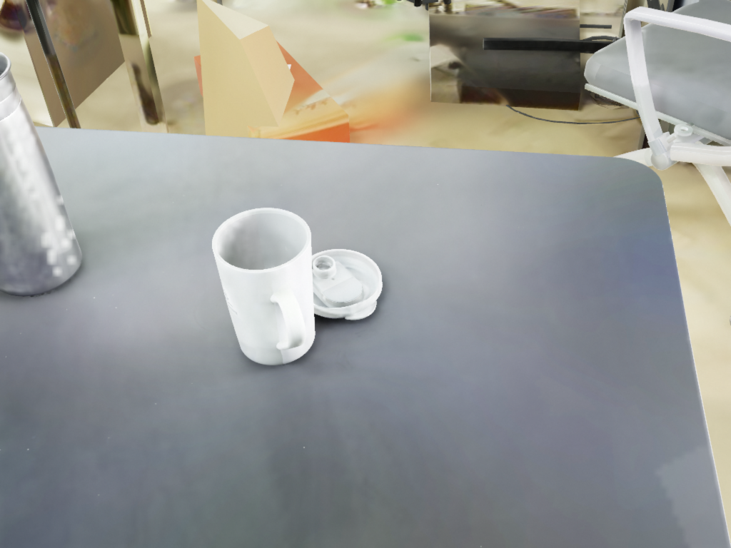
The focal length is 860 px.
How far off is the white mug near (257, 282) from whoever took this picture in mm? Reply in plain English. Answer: Looks like 709 millimeters.
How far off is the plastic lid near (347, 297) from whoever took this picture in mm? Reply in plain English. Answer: Looks like 841 millimeters.
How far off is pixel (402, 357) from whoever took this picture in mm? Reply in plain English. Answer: Looks like 794 millimeters.
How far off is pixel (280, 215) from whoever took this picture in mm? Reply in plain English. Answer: Looks like 761 millimeters.
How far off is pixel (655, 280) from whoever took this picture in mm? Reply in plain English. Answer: Looks like 860 millimeters.
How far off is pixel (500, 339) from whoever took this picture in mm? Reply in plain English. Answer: Looks like 807 millimeters.
